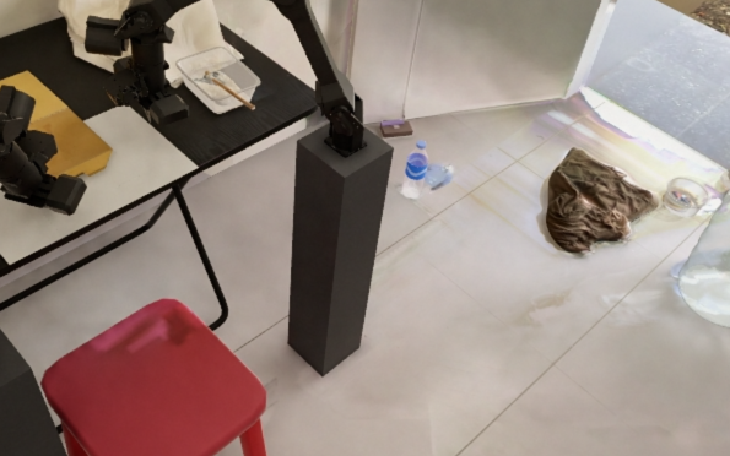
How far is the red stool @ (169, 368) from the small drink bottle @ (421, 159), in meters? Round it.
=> 1.2 m
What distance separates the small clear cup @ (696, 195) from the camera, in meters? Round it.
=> 2.6 m
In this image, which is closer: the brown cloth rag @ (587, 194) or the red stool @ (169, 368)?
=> The red stool
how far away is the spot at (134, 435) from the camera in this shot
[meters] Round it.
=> 1.3 m
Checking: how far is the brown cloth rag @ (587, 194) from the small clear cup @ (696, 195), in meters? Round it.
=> 0.4 m
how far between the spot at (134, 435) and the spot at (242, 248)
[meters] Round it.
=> 0.9 m
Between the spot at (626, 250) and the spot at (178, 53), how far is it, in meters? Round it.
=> 1.6 m
